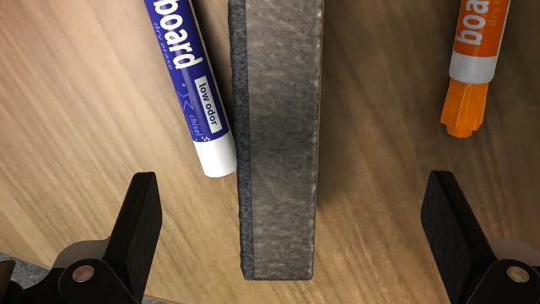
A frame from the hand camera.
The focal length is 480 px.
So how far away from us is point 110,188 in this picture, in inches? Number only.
9.4
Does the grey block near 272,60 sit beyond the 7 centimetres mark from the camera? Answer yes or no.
yes
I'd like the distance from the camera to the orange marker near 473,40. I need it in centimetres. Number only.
18.7
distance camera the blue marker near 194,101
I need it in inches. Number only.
7.8
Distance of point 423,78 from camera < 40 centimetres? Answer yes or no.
yes
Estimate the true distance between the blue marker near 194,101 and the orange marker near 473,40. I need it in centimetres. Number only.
11.4
